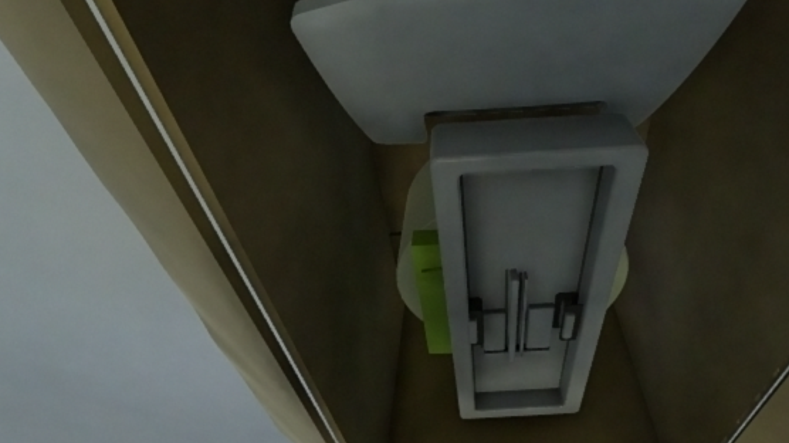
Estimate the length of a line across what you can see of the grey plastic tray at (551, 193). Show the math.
Actual span ≈ 5.7 cm
Edge pixels: (442, 271), (618, 261)
Span in the image = √((618 - 442)² + (271 - 261)²) = 176 px
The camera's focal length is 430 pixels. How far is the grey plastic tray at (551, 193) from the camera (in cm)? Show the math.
Distance from the camera = focal length · actual span / span in the image = 430 · 5.7 / 176 = 13.9 cm
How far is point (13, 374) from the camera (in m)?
0.336
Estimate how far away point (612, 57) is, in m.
0.094
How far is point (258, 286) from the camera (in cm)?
9.5
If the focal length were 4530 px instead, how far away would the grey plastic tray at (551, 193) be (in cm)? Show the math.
Distance from the camera = focal length · actual span / span in the image = 4530 · 5.7 / 176 = 146.7 cm
